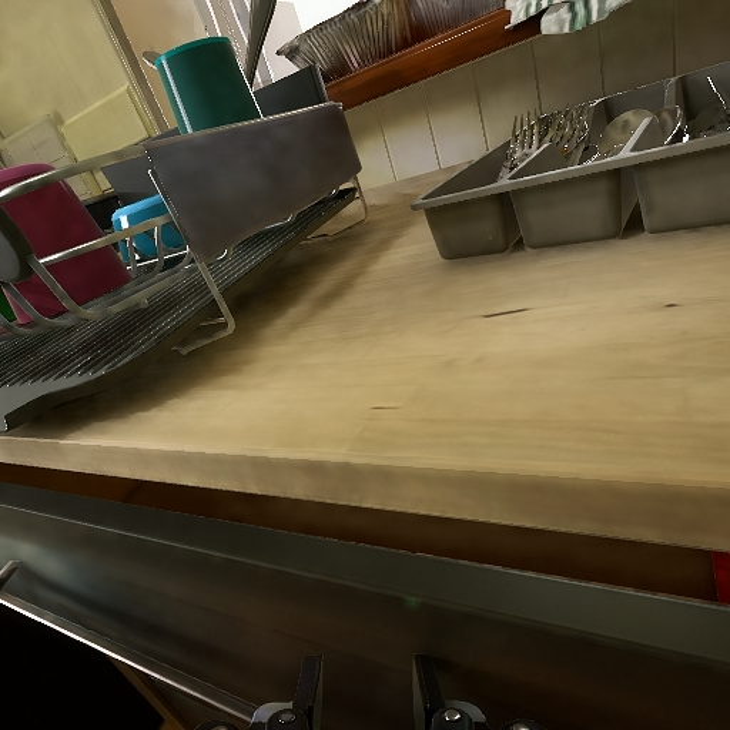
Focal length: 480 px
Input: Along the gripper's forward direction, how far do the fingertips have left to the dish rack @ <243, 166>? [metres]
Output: 0.110 metres or so.
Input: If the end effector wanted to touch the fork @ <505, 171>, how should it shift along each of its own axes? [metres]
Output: Move the gripper 0.106 metres right, 0.283 metres up and 0.156 metres forward.
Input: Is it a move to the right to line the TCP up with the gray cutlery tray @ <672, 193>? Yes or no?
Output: yes
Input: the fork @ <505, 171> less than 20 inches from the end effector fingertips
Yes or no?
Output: yes
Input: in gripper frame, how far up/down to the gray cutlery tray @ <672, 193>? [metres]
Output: Move the gripper 0.207 metres up.
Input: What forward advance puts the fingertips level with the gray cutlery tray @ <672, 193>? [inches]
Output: About 1.2 inches, forward only.
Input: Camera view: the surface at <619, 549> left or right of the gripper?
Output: Hmm, right.
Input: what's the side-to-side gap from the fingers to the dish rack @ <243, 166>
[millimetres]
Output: From here, 82 millimetres left.
